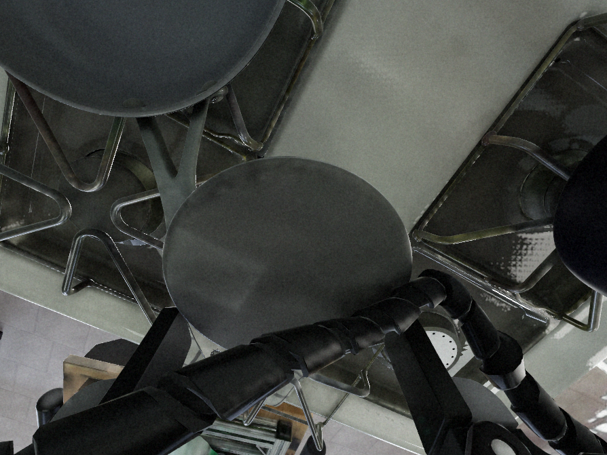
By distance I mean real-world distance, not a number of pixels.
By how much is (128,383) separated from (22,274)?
320mm

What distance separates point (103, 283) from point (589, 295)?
544 millimetres

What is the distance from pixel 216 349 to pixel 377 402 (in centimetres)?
29.4

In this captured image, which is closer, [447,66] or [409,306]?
[409,306]

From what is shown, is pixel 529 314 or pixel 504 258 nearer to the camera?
pixel 504 258

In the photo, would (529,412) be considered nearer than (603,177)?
Yes

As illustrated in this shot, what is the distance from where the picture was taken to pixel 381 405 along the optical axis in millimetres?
346

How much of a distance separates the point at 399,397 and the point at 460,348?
0.408ft

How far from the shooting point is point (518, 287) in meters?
0.24

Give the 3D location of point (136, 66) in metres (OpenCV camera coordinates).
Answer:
(-0.119, -0.116, 0.158)

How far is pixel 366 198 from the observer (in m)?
0.07

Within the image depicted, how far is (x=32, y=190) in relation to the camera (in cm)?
24.8

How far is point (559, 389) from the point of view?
31.5 centimetres

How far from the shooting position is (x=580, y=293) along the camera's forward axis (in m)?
0.28

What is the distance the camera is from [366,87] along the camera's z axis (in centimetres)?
19.8

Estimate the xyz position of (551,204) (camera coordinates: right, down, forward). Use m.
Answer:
(0.233, -0.023, 0.229)

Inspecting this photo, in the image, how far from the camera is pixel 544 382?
1.037 ft
